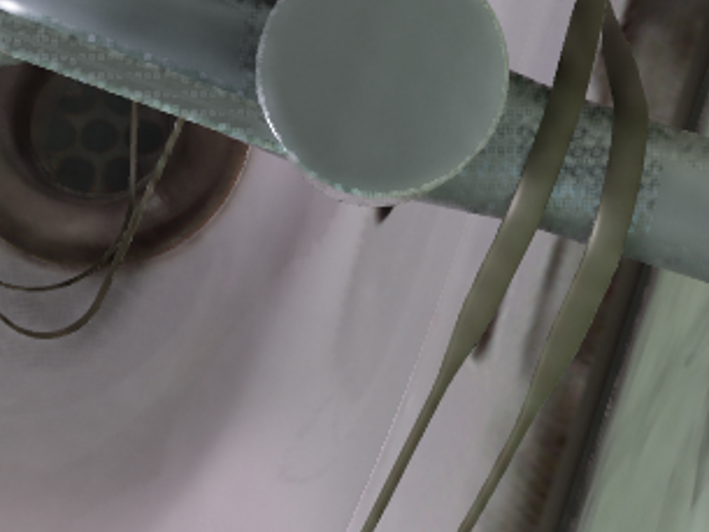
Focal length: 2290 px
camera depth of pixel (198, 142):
552 mm
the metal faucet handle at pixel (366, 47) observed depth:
217 mm
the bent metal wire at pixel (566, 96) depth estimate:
263 mm
